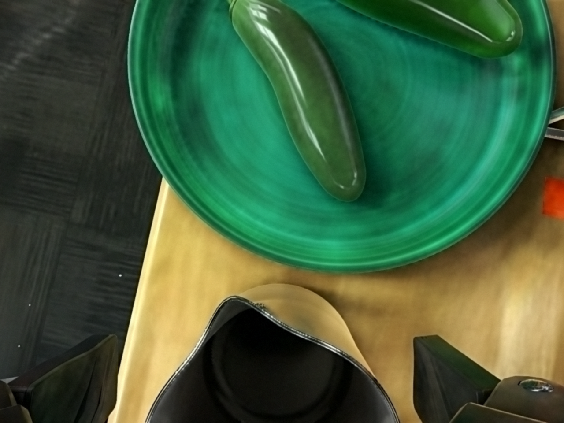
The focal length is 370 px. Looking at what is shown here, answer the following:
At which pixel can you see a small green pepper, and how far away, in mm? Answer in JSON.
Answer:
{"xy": [310, 104], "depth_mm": 153}

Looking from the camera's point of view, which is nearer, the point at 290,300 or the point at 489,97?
the point at 290,300

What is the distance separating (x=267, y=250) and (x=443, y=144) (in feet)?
0.327

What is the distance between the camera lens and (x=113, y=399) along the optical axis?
0.351 ft

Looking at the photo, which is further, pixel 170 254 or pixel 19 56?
pixel 19 56

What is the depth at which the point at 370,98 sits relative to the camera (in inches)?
7.14

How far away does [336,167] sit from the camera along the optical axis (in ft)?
0.513

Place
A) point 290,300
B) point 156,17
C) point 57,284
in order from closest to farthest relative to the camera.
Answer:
point 290,300 < point 156,17 < point 57,284

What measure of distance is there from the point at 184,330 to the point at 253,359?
3.6cm

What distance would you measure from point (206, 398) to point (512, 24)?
0.671 ft

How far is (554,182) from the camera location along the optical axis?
0.183 metres

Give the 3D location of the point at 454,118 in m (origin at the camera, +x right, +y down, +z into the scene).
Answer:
(0.084, -0.045, 0.181)

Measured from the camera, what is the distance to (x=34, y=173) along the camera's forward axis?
94.3cm

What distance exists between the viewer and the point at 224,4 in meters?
0.183

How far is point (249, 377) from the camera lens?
17.8cm

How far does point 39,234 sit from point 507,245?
1.042m

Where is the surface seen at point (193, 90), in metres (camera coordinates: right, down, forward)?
(-0.043, -0.059, 0.181)

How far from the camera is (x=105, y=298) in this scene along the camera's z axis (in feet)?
3.051
